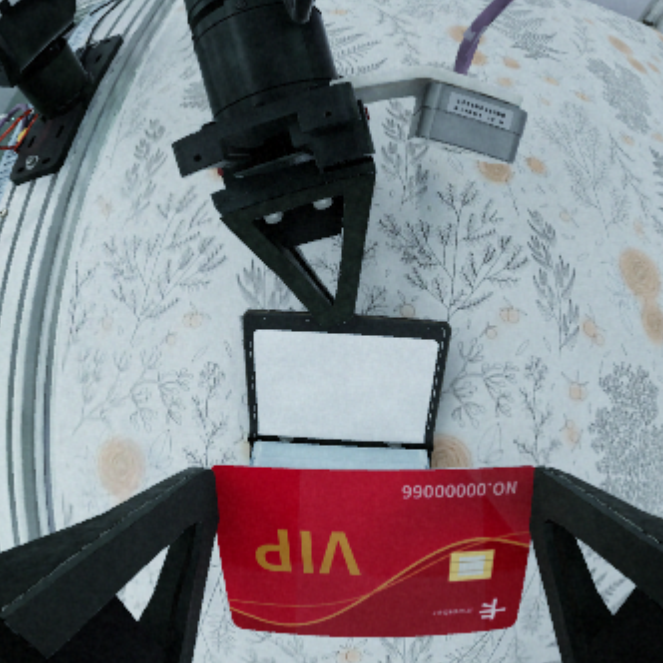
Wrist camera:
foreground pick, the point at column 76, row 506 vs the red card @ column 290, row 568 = red card @ column 290, row 568
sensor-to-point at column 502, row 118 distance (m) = 0.126
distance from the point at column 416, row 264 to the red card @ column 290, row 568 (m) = 0.201
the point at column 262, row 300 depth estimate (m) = 0.248
